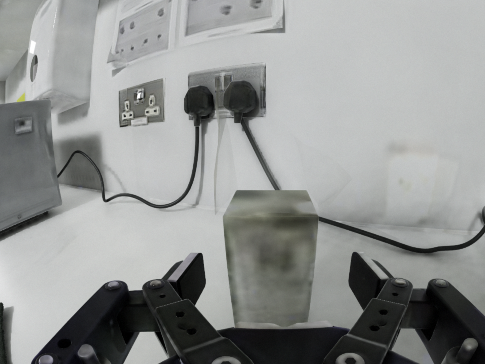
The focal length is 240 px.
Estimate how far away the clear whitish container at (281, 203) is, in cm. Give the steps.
Physical size ~ 4.6 cm
Edge pixels: (214, 202), (329, 205)
Size in the image = sqrt((329 - 214)**2 + (205 - 202)**2) = 115 px
Depth = focal length * physical size / size in the image = 240 * 4.6 / 115 = 9.6 cm
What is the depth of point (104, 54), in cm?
42.2
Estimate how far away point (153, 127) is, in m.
0.427
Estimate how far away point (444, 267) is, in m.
0.226
